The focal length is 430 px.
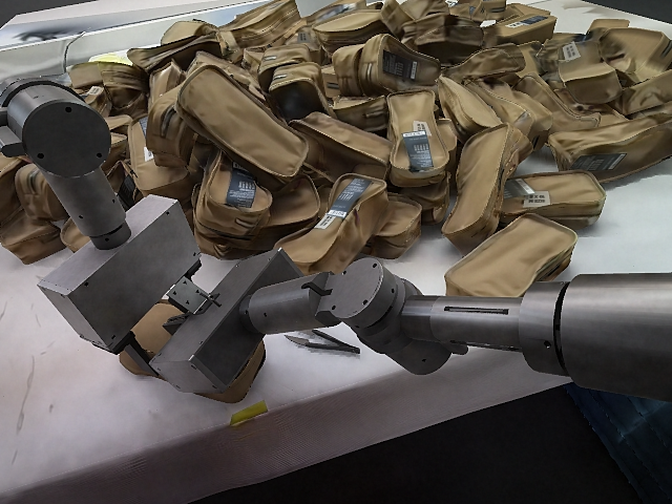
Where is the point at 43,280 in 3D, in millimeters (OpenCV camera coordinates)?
(-268, 26, 398)

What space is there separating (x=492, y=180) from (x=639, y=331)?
451mm

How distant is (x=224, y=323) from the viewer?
0.384 m

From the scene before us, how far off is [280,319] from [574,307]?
8.56 inches

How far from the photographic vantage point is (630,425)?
0.981 m

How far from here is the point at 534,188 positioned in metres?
0.665

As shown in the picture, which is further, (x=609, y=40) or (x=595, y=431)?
(x=595, y=431)

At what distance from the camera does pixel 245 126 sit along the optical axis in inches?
24.68

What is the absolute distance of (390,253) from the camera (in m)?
0.648

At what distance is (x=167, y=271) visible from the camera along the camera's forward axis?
18.93 inches

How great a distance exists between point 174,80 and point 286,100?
14.11 inches

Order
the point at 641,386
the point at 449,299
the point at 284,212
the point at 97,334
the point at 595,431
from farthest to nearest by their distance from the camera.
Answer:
the point at 595,431, the point at 284,212, the point at 97,334, the point at 449,299, the point at 641,386

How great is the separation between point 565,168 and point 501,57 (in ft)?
0.796

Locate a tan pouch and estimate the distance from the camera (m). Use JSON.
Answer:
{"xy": [476, 162], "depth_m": 0.671}

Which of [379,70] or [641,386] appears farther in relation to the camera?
[379,70]

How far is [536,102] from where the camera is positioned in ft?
2.418

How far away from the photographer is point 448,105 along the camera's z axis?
751 mm

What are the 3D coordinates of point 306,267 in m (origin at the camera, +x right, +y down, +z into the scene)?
(-0.040, 0.020, 0.577)
